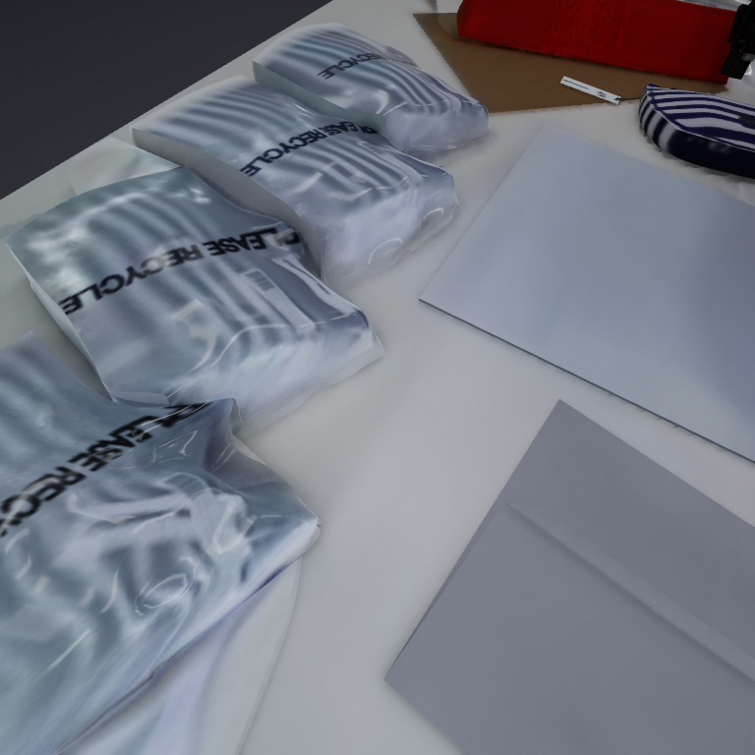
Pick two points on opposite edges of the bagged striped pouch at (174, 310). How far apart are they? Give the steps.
True size ~ 26.4 cm
Endpoints: (94, 368), (291, 227)
Apparent size = sqrt((291 - 94)**2 + (368 - 227)**2) = 242 px
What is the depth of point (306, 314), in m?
0.514
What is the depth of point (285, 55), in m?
0.753
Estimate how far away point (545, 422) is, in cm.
54.9
